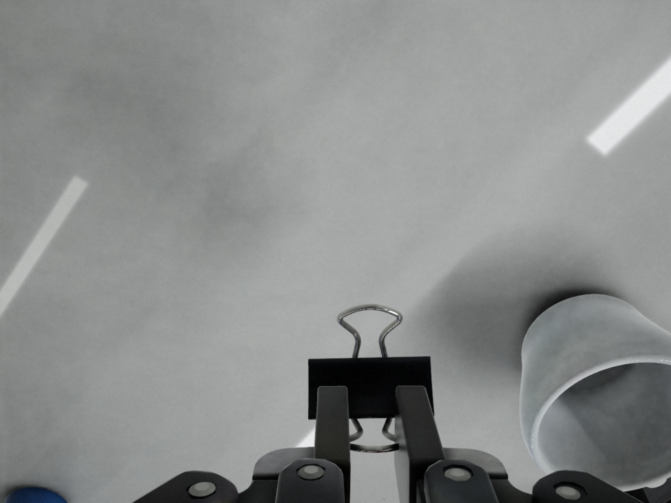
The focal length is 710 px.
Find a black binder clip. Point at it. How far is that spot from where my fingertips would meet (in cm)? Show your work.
Where the fingertips would meet: at (371, 426), depth ≈ 17.4 cm
Black binder clip: at (360, 375), depth ≈ 18.6 cm
Ahead = object depth − fingertip depth = 18.6 − 17.4 = 1.2 cm
Right of the fingertips ≈ -0.2 cm
Down from the fingertips ≈ -1.0 cm
Distance = √(ahead² + right² + down²) = √(1.2² + (-0.2)² + (-1.0)²) = 1.6 cm
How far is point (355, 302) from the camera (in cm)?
26.1
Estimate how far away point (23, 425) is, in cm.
29.2
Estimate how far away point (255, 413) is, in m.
0.290
